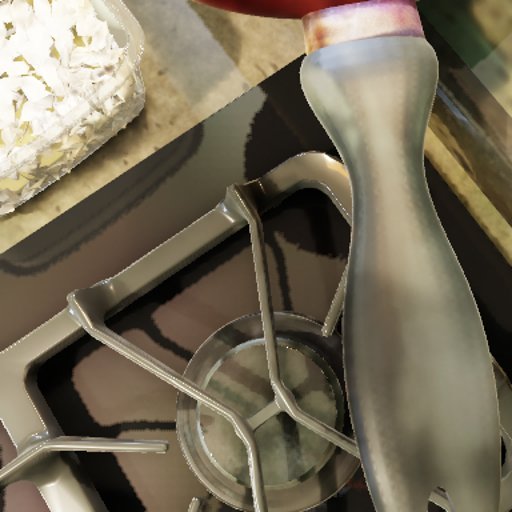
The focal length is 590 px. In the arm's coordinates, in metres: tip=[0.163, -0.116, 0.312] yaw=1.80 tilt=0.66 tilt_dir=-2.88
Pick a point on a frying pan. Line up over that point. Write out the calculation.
Frying pan: pixel (376, 128)
Where the gripper would land: (349, 391)
Offset right in the image ~ 0.012 m
Offset up in the image ~ 0.072 m
Image right, in the arm's axes = (cos(yaw), sin(yaw)) = (cos(1.80), sin(1.80)) = (-0.227, 0.974)
Image up, in the arm's axes = (-sin(yaw), cos(yaw)) = (-0.974, -0.227)
Move = offset right * image right + offset up * image up = 0.012 * (-0.227, 0.974) + 0.072 * (-0.974, -0.227) = (-0.073, -0.005) m
Target = tip + move = (0.163, -0.116) + (-0.073, -0.005) = (0.090, -0.121) m
Length of the move = sqrt((-0.073)**2 + (-0.005)**2) = 0.073 m
Lined up to begin with (within 0.02 m)? 0.073 >= 0.02, so no
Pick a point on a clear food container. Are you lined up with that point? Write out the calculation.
Clear food container: pixel (83, 128)
Where the gripper would land: (349, 391)
Offset right in the image ~ -0.152 m
Offset up in the image ~ 0.150 m
Image right, in the arm's axes = (cos(yaw), sin(yaw)) = (cos(1.80), sin(1.80)) = (-0.227, 0.974)
Image up, in the arm's axes = (-sin(yaw), cos(yaw)) = (-0.974, -0.227)
Move = offset right * image right + offset up * image up = -0.152 * (-0.227, 0.974) + 0.150 * (-0.974, -0.227) = (-0.112, -0.182) m
Target = tip + move = (0.163, -0.116) + (-0.112, -0.182) = (0.051, -0.298) m
Length of the move = sqrt((-0.112)**2 + (-0.182)**2) = 0.214 m
Lined up (within 0.02 m)? 0.214 >= 0.02, so no
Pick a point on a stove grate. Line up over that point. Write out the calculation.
Stove grate: pixel (50, 450)
Where the gripper would land: (349, 391)
Offset right in the image ~ -0.148 m
Offset up in the image ~ -0.025 m
Image right, in the arm's axes = (cos(yaw), sin(yaw)) = (cos(1.80), sin(1.80)) = (-0.227, 0.974)
Image up, in the arm's axes = (-sin(yaw), cos(yaw)) = (-0.974, -0.227)
Move = offset right * image right + offset up * image up = -0.148 * (-0.227, 0.974) + (-0.025) * (-0.974, -0.227) = (0.058, -0.138) m
Target = tip + move = (0.163, -0.116) + (0.058, -0.138) = (0.221, -0.254) m
Length of the move = sqrt(0.058**2 + (-0.138)**2) = 0.150 m
Lined up to begin with (within 0.02 m)? 0.150 >= 0.02, so no
